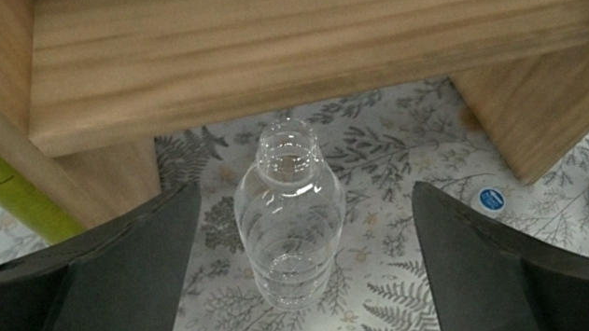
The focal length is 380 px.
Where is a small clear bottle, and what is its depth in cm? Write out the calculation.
Location: (293, 236)
Edges: (239, 231), (345, 195)
Size in pixels = sqrt((345 - 239)^2 + (231 - 195)^2) = 112 px
True size ≈ 6.2 cm
Distance from the camera = focal length * true size / size in pixels = 380 * 6.2 / 112 = 21.0 cm
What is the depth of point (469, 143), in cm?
43.5
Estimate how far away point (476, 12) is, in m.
0.21
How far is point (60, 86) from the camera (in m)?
0.17
